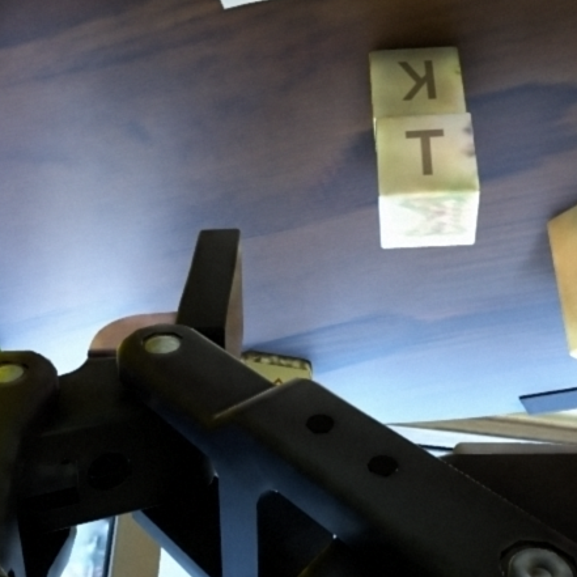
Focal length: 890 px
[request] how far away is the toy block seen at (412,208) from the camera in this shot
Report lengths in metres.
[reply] 0.266 m
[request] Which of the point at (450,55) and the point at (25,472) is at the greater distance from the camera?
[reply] The point at (450,55)
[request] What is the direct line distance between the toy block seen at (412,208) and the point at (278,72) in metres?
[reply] 0.075 m
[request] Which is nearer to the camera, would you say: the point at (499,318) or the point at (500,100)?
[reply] The point at (500,100)
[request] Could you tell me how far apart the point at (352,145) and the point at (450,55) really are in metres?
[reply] 0.062 m
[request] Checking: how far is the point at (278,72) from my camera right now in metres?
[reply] 0.302 m
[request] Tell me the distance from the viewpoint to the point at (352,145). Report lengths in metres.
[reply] 0.336 m
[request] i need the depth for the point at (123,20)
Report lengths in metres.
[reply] 0.283 m
